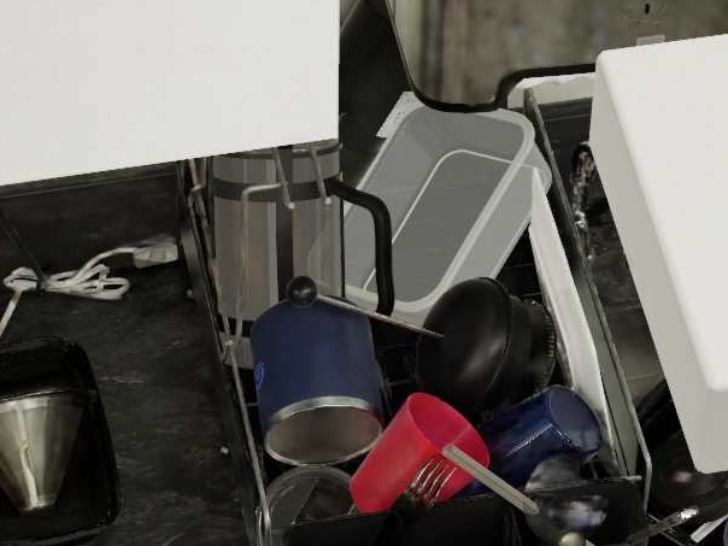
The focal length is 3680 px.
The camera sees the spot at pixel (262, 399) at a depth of 8.8 feet.
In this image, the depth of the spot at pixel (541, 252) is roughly 8.9 feet.
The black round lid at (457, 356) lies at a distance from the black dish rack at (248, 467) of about 0.6 feet.
